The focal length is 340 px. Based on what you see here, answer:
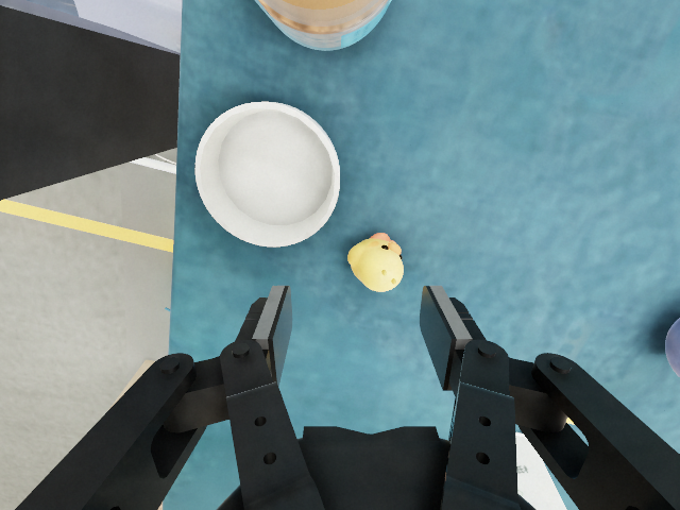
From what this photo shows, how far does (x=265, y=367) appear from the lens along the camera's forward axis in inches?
3.72

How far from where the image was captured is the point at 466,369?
9.4cm

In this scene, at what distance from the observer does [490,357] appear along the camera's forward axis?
0.320ft

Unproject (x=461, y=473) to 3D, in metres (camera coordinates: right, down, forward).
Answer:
(0.022, 0.040, 0.063)

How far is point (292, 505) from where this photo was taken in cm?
5.5

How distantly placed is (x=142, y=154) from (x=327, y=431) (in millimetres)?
511

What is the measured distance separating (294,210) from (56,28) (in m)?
0.27

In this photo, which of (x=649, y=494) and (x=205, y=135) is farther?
(x=205, y=135)

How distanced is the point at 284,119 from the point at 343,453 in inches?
6.36

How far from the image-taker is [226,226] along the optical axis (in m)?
0.18

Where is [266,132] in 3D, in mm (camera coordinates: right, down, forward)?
(-40, -67, 184)

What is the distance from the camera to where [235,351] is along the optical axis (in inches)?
3.86

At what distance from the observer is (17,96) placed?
26.2 centimetres

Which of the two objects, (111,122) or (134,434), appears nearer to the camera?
(134,434)

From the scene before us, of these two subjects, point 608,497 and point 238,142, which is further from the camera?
point 238,142

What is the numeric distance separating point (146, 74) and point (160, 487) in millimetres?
480

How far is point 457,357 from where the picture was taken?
10.6 cm

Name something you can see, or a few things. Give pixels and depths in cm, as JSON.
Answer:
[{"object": "small yellow duck", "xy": [379, 260], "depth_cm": 19.9}]
